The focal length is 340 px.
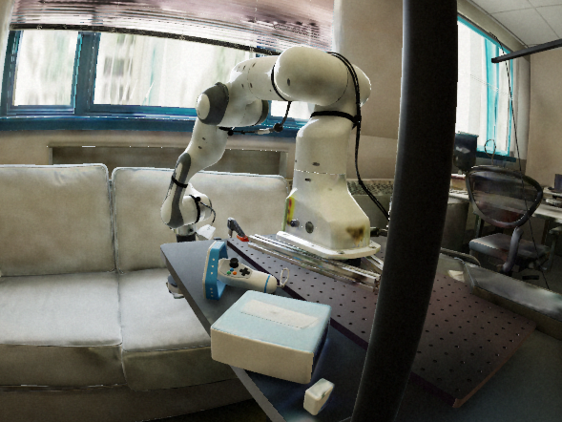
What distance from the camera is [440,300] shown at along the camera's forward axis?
19.84 inches

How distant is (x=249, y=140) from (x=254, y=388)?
6.005 feet

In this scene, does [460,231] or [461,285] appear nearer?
[461,285]

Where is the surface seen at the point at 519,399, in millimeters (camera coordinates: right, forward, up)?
(262, 267, -216)

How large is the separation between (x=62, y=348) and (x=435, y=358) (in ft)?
3.02

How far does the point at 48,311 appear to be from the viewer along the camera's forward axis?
88.8 cm

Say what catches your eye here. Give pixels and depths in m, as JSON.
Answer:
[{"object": "white controller", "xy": [214, 281], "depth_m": 0.485}, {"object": "blue box", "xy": [294, 324], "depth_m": 0.365}]

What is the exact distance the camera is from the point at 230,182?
1.66 meters

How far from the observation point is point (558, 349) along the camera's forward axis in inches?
13.36

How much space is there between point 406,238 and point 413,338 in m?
0.07

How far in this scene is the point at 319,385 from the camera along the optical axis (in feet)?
0.97

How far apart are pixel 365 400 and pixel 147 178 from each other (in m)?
1.47

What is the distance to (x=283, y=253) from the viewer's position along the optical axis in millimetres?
674

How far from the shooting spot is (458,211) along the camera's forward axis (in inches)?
86.45

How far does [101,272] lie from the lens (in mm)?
1355

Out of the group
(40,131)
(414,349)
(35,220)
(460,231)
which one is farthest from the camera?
(460,231)

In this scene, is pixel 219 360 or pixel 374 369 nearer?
pixel 374 369

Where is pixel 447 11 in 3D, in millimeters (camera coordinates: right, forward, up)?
(90, 143, 107)
